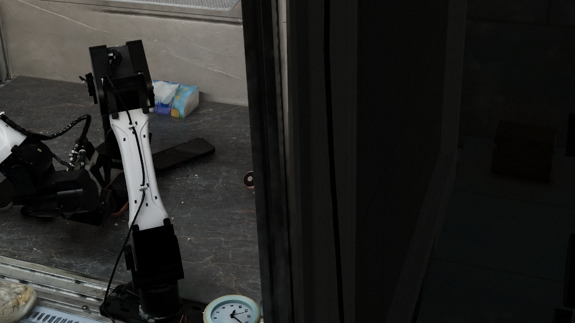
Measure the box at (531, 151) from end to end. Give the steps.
Real size ≈ 11.8 cm
Edge pixels: (493, 146), (553, 155)
Size in the image = √((553 − 493)² + (155 − 146)²) = 61 px
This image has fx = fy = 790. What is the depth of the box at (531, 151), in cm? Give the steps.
Depth = focal length × real size / size in the image = 790 × 11.8 / 61 = 152.8 cm
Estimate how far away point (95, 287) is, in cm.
140.2
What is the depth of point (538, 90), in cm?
175.2
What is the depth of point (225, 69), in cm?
203.4
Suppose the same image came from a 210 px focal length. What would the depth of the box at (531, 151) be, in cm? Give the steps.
Depth = focal length × real size / size in the image = 210 × 11.8 / 61 = 40.6 cm
